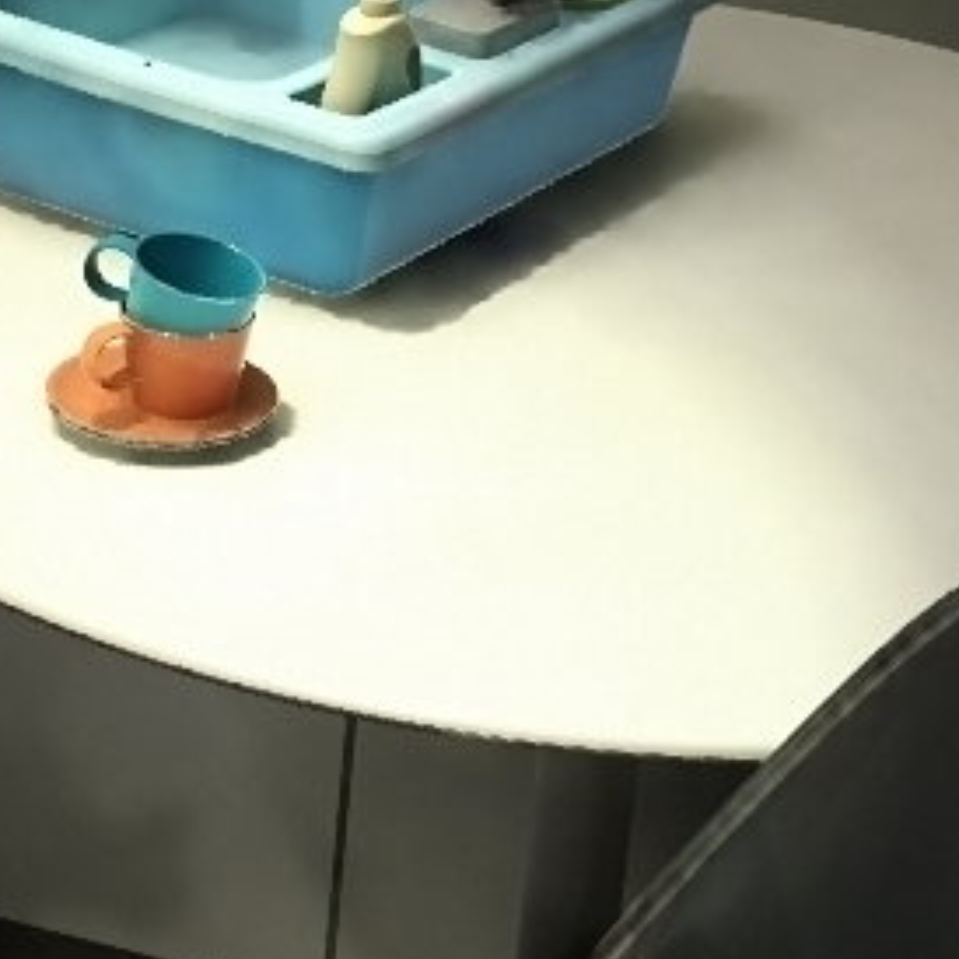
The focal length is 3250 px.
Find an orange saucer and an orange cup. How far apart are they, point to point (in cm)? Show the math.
Orange saucer: pixel (117, 411), depth ≈ 141.9 cm
Orange cup: pixel (155, 386), depth ≈ 140.9 cm
Difference across the image ≈ 2.2 cm
Depth difference = 141.9 - 140.9 = 1.0 cm
Total distance = √(difference across the image² + depth difference²) = √(2.2² + 1.0²) = 2.4 cm
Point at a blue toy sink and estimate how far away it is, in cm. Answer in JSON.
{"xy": [190, 8], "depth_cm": 177.2}
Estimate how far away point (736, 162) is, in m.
1.820
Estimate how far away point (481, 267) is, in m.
1.635
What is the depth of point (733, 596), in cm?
135.4
